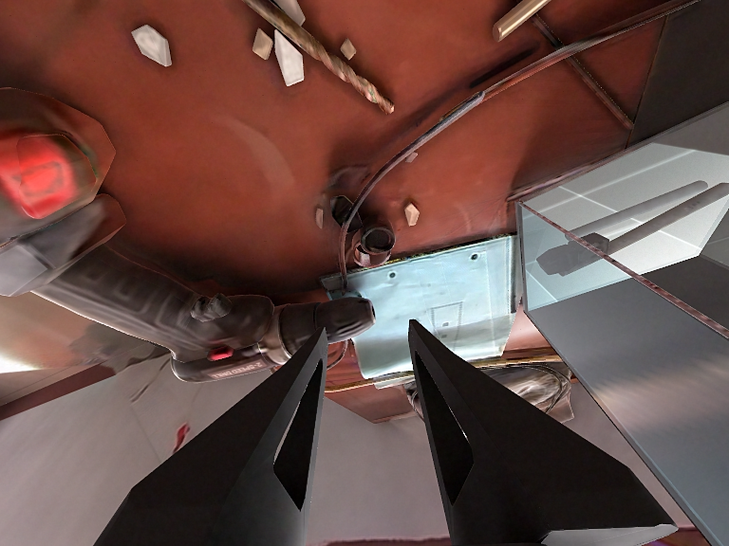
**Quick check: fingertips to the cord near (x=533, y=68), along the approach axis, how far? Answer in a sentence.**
Along the tool axis, the cord near (x=533, y=68) sits beyond the tool tip by 5.8 centimetres.

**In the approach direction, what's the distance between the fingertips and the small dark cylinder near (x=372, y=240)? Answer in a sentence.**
Measured along the approach axis, the fingertips are short of the small dark cylinder near (x=372, y=240) by 6.2 centimetres.

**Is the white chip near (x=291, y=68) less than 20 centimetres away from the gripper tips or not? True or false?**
true

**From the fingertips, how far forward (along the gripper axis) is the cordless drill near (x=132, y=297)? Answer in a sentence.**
The gripper's remaining advance to be level with the cordless drill near (x=132, y=297) is 3.5 centimetres.

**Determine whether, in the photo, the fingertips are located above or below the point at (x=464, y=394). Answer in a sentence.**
The fingertips appear above the point at (x=464, y=394) in the photo.

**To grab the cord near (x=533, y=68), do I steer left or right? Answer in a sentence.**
In the photo, the cord near (x=533, y=68) is found to the right of the gripper.

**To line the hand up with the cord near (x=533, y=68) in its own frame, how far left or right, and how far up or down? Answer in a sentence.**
To line the gripper up with the cord near (x=533, y=68) in its own frame, it should move 8.3 centimetres to the right and 11.7 centimetres up.

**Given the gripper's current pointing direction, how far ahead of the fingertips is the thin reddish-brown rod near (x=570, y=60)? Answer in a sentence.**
The thin reddish-brown rod near (x=570, y=60) lies ahead of the gripper tips, along the gripper axis, by 6.2 centimetres.

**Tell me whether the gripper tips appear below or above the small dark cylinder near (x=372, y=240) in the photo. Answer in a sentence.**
The gripper tips appear below the small dark cylinder near (x=372, y=240) in the photo.

